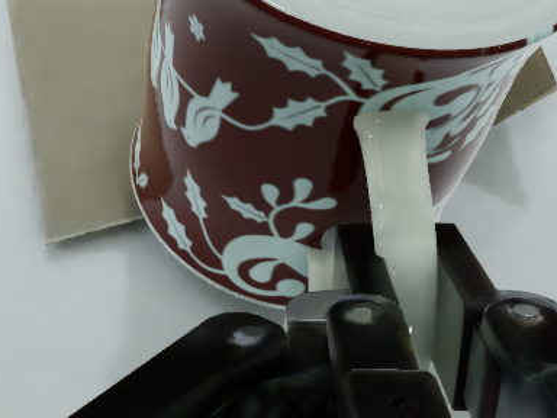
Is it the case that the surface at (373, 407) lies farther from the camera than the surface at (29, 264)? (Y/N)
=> N.
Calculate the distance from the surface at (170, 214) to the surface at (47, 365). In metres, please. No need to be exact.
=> 0.06 metres.
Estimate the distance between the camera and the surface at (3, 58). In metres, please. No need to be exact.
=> 0.26 metres.
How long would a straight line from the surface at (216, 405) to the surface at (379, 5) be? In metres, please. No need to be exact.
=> 0.08 metres.
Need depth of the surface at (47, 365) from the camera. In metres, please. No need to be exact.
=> 0.22 metres.
